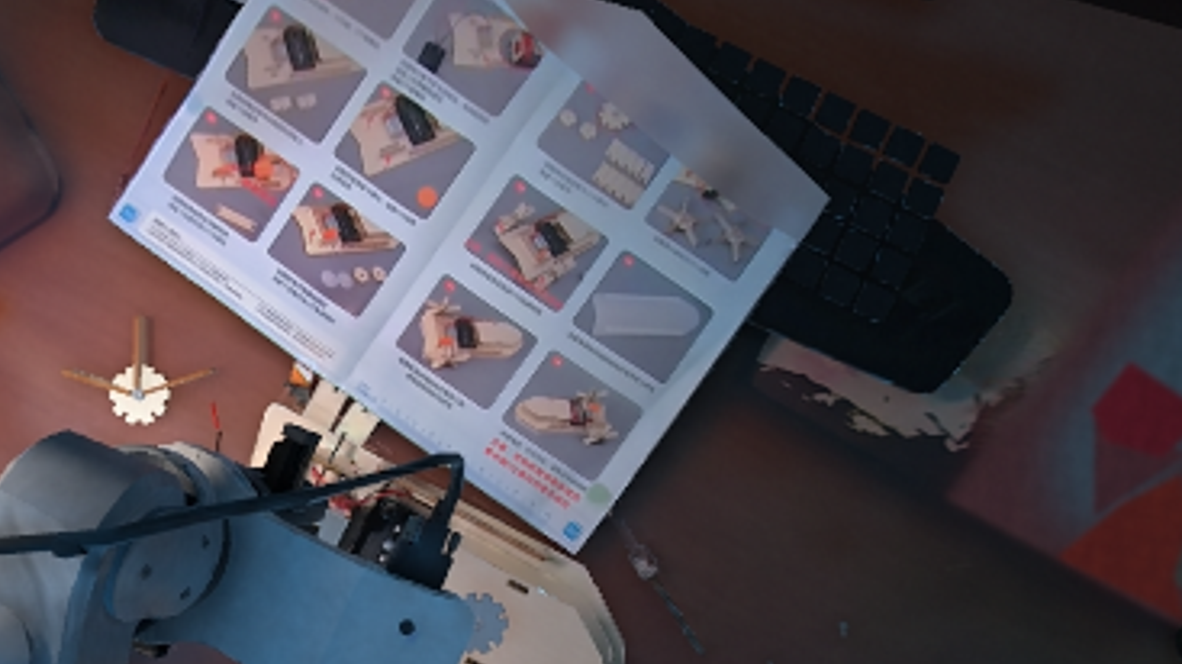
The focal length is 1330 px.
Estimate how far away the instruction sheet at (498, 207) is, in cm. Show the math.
Actual span: about 28.3 cm
Edges: (232, 22), (717, 360)
Apparent span = sqrt((717 - 232)^2 + (360 - 22)^2) = 591 px
Distance = focal length * actual span / apparent span = 1330 * 28.3 / 591 = 63.7 cm
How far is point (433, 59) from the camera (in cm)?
62.6
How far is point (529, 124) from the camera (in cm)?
62.8
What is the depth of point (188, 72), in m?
0.65
